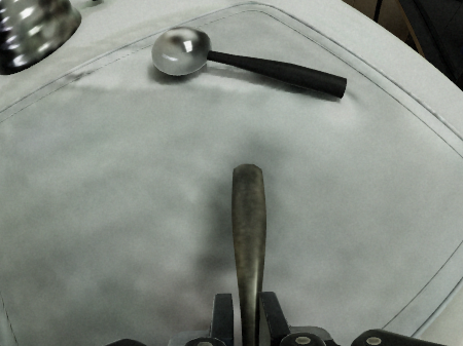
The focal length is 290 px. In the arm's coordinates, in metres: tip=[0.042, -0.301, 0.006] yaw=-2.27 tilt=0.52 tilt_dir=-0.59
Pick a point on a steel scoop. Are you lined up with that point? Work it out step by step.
Steel scoop: pixel (188, 48)
Going straight down, the gripper lands at: (244, 315)
Offset right in the picture ≈ -0.038 m
Offset up in the picture ≈ 0.191 m
Picture right, in the arm's axes = (cos(yaw), sin(yaw)) = (cos(-2.27), sin(-2.27)) = (-0.644, -0.765)
Picture up, in the arm's axes = (-sin(yaw), cos(yaw)) = (0.765, -0.644)
Move = offset right · picture right + offset up · picture up = -0.038 · (-0.644, -0.765) + 0.191 · (0.765, -0.644) = (0.171, -0.094) m
New position = tip + move = (0.042, -0.301) + (0.171, -0.094) = (0.213, -0.395) m
Length of the move = √(0.171² + (-0.094)²) = 0.195 m
Lined up (within 0.02 m)? 0.195 ≥ 0.02, so no
